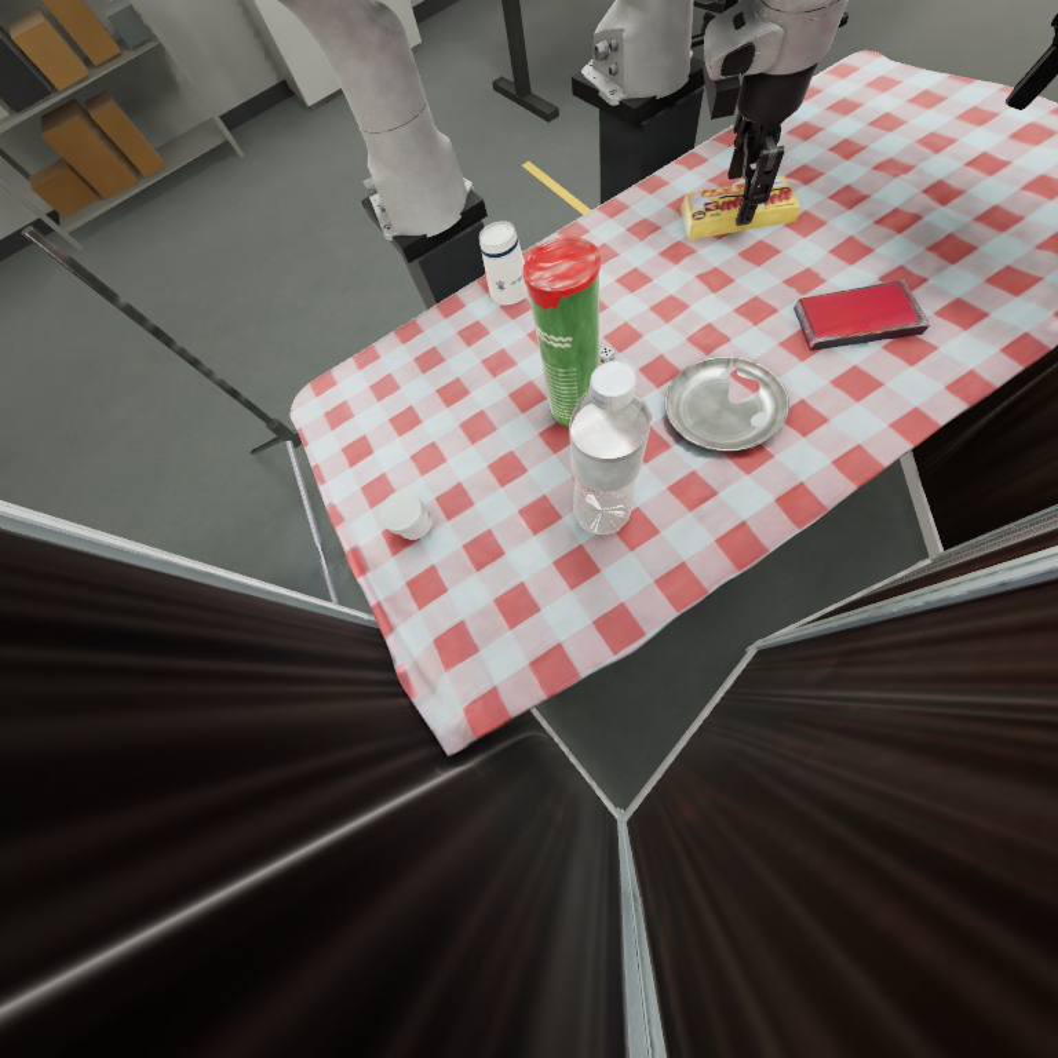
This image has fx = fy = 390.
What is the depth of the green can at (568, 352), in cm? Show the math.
Actual size ≈ 6.1 cm
Edge pixels: (541, 358), (598, 347)
Apparent size = sqrt((598 - 541)^2 + (358 - 347)^2) = 58 px
Distance = focal length * actual size / apparent size = 390 * 6.1 / 58 = 41.0 cm
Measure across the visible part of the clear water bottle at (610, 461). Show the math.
Actual size ≈ 5.9 cm
Edge pixels: (571, 460), (641, 462)
Apparent size = sqrt((641 - 571)^2 + (462 - 460)^2) = 70 px
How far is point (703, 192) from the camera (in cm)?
60.8
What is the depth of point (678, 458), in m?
0.48
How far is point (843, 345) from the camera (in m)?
0.49
